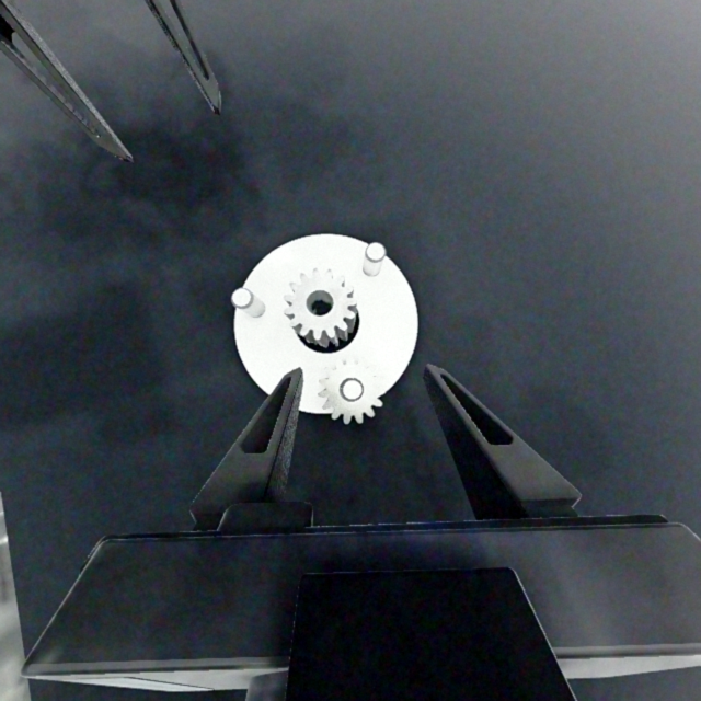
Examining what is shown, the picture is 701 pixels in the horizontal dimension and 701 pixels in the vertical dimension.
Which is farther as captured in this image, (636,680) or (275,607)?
(636,680)

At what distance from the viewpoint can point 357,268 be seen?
0.585ft

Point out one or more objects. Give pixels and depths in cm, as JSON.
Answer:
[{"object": "silver gear", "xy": [309, 297], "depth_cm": 13.2}]

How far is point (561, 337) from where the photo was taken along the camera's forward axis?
0.184m

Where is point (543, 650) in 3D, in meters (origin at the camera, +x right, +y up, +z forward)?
(0.022, -0.034, 0.026)

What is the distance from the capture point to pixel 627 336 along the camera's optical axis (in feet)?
0.607

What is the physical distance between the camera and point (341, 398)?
143 mm

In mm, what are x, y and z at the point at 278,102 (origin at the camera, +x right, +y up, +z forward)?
(-63, 216, 202)

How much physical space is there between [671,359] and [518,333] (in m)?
0.124

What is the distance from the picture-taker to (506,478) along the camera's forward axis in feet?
0.197

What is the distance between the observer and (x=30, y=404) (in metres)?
0.171

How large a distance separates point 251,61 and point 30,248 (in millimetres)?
242

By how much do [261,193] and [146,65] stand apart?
0.160 meters

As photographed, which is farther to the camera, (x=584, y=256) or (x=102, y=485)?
(x=584, y=256)

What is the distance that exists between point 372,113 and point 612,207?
0.221 metres

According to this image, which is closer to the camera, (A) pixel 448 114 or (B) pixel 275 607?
(B) pixel 275 607

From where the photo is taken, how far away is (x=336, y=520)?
0.166 metres

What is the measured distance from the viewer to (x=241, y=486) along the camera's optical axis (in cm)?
5.7
